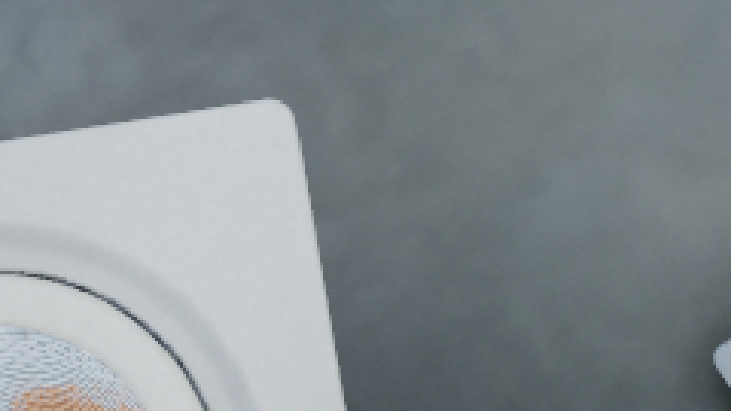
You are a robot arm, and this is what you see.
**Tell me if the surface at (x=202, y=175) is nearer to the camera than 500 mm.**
yes

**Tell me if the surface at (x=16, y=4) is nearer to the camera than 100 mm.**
no

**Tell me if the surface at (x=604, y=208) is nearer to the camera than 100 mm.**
no

